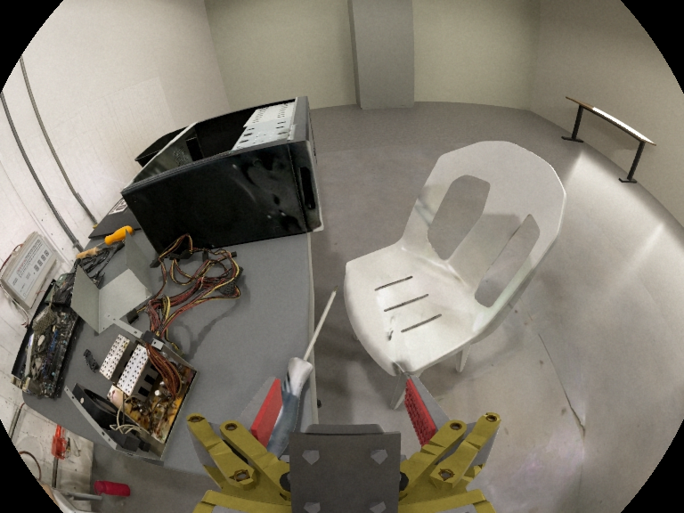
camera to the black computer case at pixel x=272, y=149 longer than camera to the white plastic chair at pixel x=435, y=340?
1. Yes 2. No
2
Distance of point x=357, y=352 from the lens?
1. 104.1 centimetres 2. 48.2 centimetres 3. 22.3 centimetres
1
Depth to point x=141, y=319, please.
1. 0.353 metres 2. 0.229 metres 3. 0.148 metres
1
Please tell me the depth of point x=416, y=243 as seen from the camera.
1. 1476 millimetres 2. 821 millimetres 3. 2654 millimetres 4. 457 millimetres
2
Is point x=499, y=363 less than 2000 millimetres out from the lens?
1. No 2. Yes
2
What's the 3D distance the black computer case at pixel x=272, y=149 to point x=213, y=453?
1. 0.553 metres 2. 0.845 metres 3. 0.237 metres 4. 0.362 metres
4
